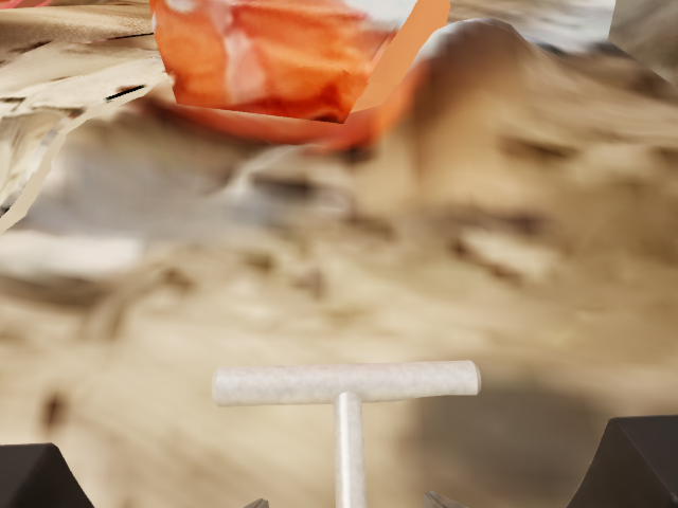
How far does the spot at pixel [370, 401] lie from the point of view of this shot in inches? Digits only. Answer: 8.0
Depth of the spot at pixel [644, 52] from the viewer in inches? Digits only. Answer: 12.6
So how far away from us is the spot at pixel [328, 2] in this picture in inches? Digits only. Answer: 10.5
